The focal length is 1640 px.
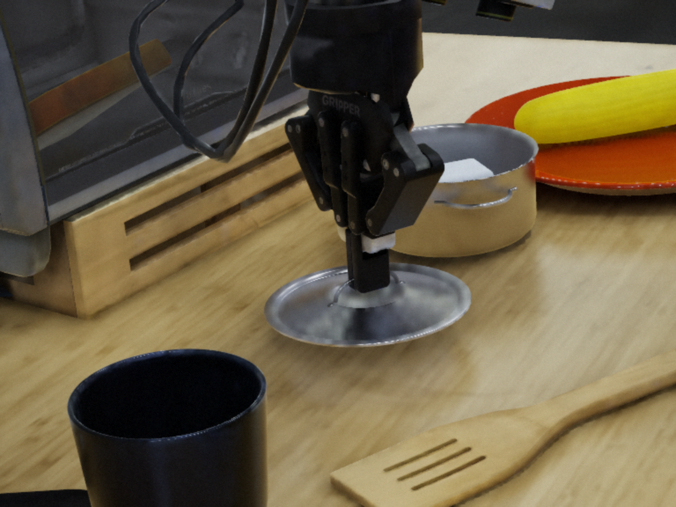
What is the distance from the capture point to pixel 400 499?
783mm

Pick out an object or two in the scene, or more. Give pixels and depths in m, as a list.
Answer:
- yellow corn toy (641, 98): 1.236 m
- wooden spatula (452, 464): 0.809 m
- silver pot lid (383, 312): 0.932 m

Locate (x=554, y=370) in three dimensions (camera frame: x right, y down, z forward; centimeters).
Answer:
(12.1, 6.5, 91.0)

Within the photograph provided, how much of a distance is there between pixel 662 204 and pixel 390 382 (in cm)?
31.0

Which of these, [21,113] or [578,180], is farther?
[578,180]

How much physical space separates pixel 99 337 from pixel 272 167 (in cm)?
21.0

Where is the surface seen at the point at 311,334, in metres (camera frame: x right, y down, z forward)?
(-0.015, 0.046, 0.925)

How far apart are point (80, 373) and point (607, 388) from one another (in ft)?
1.004

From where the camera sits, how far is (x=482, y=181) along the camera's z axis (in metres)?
1.043

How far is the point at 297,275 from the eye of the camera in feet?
3.484

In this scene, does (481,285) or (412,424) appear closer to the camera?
(412,424)

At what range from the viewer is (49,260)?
1021 millimetres

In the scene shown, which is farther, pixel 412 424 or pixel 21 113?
pixel 21 113

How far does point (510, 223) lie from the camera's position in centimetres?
106.5

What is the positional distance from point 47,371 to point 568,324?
308mm

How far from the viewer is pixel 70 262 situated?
1.009 metres

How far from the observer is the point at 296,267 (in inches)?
42.36

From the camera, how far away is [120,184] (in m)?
1.022
